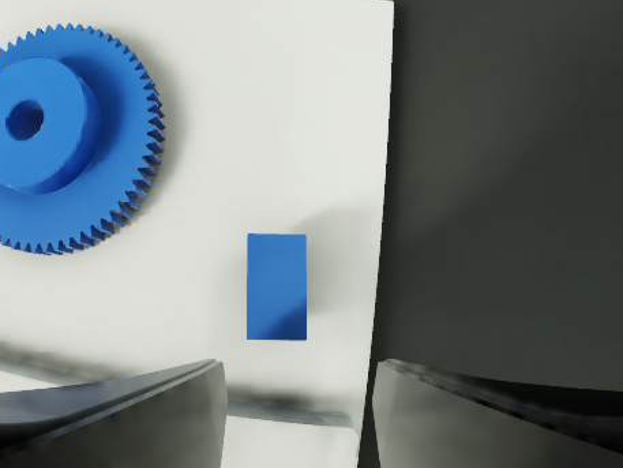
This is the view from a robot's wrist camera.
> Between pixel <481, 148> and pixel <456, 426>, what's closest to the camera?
Pixel <456, 426>
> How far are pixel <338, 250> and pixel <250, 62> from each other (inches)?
2.2 inches
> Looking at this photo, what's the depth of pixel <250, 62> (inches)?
5.5 inches
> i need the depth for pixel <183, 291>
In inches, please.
5.2 inches
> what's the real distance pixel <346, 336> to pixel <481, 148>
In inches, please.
2.5 inches
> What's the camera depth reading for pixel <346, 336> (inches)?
5.2 inches
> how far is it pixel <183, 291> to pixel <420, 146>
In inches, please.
2.9 inches
